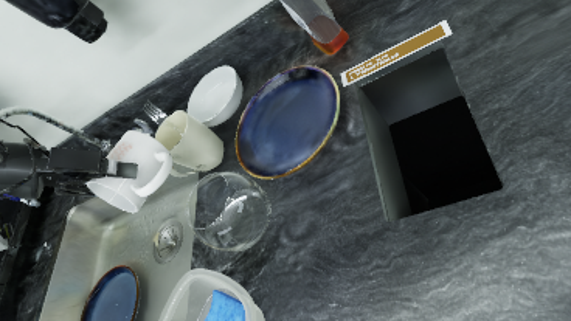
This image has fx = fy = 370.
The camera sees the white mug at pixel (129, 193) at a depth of 51.6 centimetres.
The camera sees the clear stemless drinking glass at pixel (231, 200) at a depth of 53.0 centimetres.
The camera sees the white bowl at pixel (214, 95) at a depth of 82.2 centimetres.
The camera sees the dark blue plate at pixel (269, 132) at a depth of 67.3 centimetres.
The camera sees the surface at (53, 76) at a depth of 80.6 centimetres.
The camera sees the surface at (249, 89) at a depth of 78.2 centimetres.
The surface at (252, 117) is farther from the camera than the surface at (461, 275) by 30.9 centimetres.
